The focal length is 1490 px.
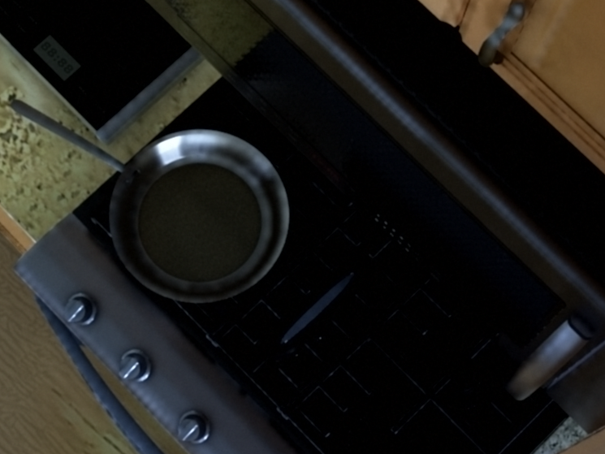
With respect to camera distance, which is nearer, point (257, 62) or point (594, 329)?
point (594, 329)

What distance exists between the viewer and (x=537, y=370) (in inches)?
58.69

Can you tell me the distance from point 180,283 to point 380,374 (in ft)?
1.107

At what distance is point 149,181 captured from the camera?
2.308 m

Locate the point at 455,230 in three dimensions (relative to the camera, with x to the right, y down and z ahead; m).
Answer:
(0.158, 0.003, 1.547)

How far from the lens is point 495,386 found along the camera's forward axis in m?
2.297

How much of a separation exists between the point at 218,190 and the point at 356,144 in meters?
0.738

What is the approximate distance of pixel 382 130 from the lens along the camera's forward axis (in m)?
1.497

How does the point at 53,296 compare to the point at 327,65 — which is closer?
the point at 327,65

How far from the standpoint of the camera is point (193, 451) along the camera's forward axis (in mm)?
2249

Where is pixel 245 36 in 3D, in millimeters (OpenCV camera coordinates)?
(-62, -207, 1623)

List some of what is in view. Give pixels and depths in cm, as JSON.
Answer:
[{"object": "stove grate", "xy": [321, 256], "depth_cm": 229.3}, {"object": "kitchen appliance", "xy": [330, 94], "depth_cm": 153.9}, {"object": "steel pan", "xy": [167, 212], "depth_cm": 229.7}]

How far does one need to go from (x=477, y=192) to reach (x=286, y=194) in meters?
0.875

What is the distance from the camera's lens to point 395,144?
1.496 meters

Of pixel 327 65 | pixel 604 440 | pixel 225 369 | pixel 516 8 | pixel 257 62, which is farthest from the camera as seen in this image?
pixel 225 369

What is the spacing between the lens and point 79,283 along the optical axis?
2.294 meters

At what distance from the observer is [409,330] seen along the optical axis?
231.5 cm

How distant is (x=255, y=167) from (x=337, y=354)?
0.313 meters
